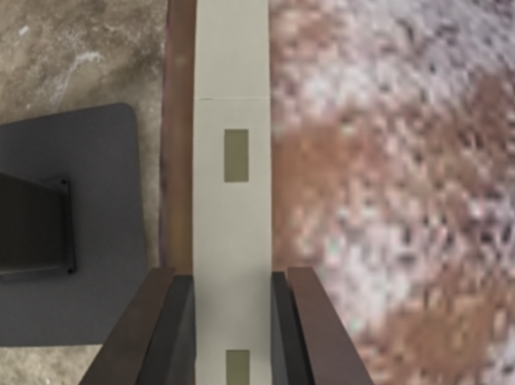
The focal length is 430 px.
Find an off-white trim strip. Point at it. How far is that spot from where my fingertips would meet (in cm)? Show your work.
Where the fingertips would meet: pixel (232, 311), depth: about 7.2 cm
Off-white trim strip: pixel (223, 376), depth: about 7.1 cm
Forward = object depth - fingertip depth = 7.1 - 7.2 = -0.1 cm
Right of the fingertips: about -0.2 cm
Down from the fingertips: about 1.1 cm
Distance = sqrt(forward^2 + right^2 + down^2) = sqrt((-0.1)^2 + (-0.2)^2 + 1.1^2) = 1.1 cm
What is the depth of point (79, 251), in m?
0.82
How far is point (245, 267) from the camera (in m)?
0.07
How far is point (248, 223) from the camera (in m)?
0.07
